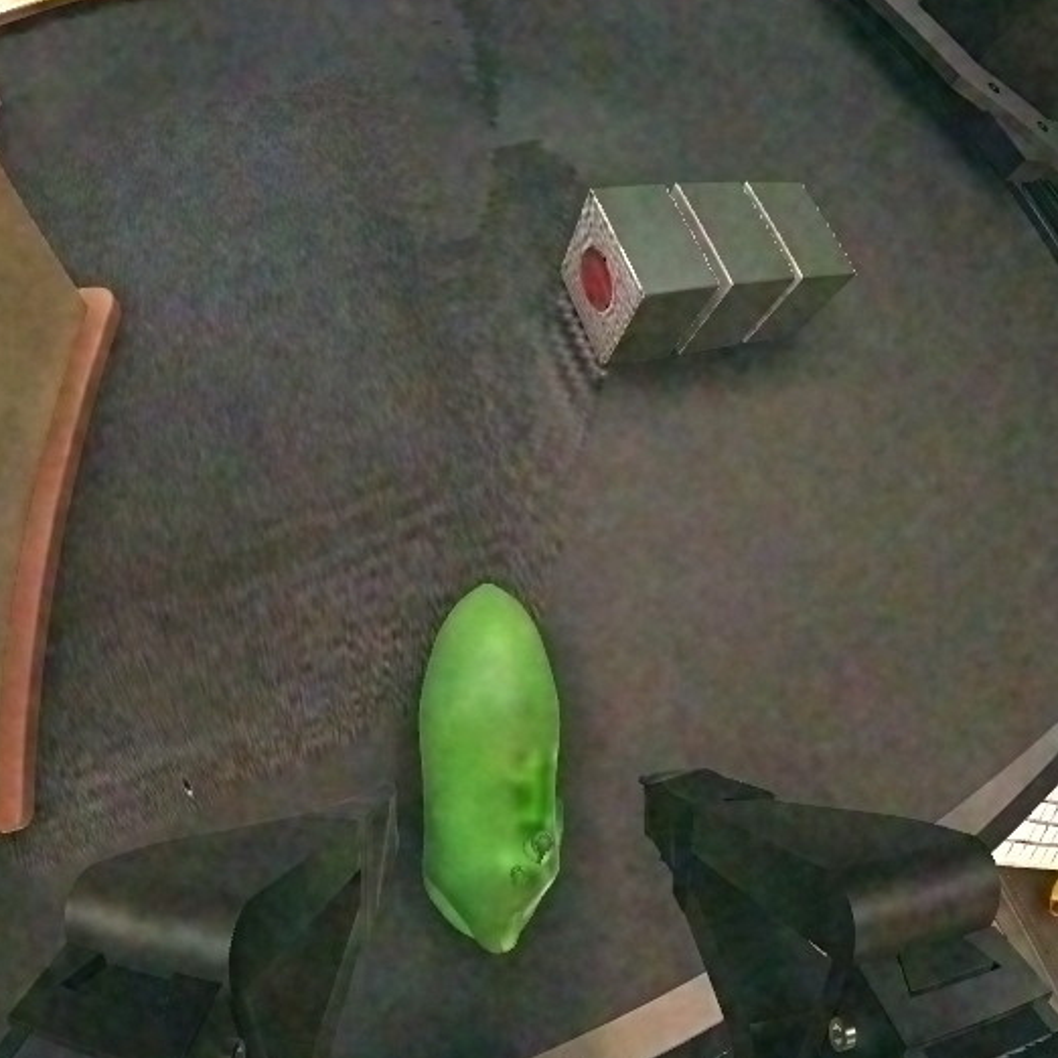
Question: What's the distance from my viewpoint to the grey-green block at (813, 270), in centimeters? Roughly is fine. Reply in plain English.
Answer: The grey-green block at (813, 270) sits about 16 centimetres away.

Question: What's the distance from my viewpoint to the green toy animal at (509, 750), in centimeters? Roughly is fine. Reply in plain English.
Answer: The green toy animal at (509, 750) sits about 13 centimetres away.

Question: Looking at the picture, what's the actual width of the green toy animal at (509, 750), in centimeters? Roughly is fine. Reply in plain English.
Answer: About 3 centimetres across.

